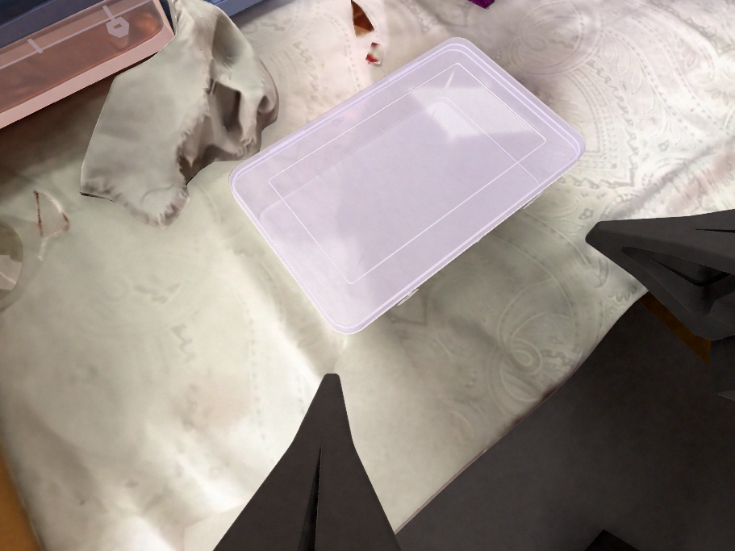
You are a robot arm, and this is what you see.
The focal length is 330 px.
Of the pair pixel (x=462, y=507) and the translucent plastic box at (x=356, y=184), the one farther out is pixel (x=462, y=507).
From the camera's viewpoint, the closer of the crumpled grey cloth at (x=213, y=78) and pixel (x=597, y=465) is the crumpled grey cloth at (x=213, y=78).
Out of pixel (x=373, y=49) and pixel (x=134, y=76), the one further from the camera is pixel (x=373, y=49).
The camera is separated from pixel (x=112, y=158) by 18.6 centimeters.
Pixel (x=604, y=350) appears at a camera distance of 41.1 centimeters.
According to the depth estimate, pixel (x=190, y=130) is 17.7 centimeters from the camera.
